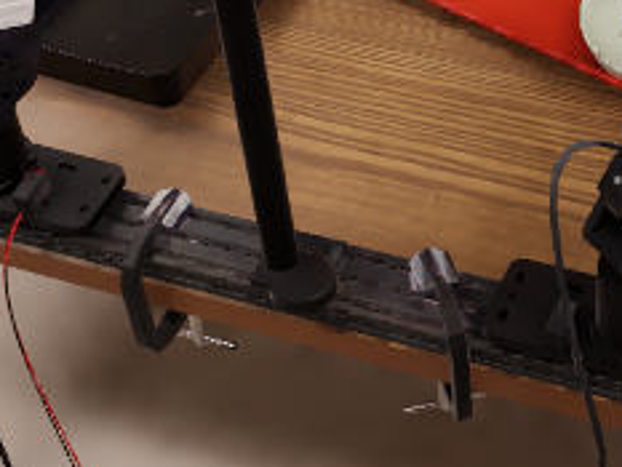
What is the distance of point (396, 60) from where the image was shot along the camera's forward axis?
4.301 feet

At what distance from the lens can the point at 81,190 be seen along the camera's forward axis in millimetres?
1189

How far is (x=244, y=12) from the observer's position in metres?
0.954

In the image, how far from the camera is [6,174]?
1.188 metres

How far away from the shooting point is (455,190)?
1.199 m

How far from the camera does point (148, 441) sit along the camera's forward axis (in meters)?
2.005

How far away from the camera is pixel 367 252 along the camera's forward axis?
3.731ft

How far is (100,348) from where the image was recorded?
212.1cm

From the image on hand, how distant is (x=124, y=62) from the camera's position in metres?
1.336
